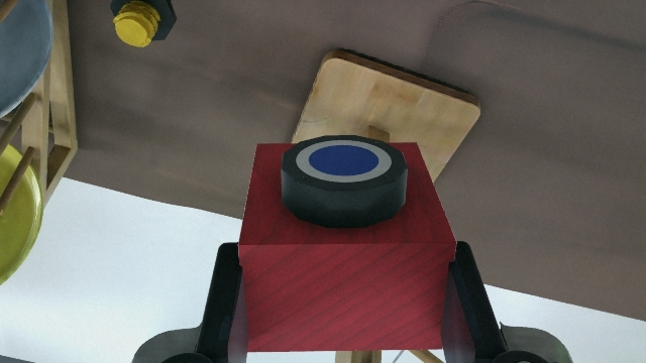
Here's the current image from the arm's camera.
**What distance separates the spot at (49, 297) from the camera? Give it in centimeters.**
roughly 94.4 cm

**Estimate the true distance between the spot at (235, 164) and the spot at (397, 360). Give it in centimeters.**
roughly 48.6 cm

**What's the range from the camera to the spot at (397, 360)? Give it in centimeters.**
roughly 96.4 cm

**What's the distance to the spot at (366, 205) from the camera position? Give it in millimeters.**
roughly 130 mm

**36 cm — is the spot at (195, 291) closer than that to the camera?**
no

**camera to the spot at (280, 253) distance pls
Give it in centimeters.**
roughly 12.8 cm

